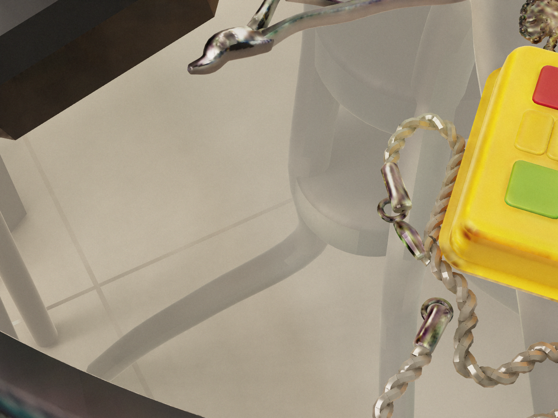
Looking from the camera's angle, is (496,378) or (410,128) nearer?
(496,378)

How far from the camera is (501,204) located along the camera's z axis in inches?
9.01

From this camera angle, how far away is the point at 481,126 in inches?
10.19

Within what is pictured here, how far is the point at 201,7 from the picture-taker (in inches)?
7.63

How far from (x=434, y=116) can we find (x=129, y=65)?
0.333ft

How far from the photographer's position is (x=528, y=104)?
246 millimetres

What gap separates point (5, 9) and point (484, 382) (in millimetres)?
138

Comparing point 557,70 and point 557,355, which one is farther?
point 557,70

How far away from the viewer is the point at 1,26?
0.175 metres

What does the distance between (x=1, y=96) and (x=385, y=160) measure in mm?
115

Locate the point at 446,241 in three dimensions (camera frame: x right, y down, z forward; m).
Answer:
(0.043, 0.008, 0.239)

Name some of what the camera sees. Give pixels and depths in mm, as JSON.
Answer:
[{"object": "twisted rope bracelet", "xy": [400, 202], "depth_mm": 248}]

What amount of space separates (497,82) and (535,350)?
0.078 m

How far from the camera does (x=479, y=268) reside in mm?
235

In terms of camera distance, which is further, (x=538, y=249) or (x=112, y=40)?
(x=538, y=249)

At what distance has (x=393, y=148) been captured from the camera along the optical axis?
0.848ft

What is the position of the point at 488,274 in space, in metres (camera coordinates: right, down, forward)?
(0.053, 0.017, 0.234)

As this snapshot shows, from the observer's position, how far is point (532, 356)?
225 millimetres
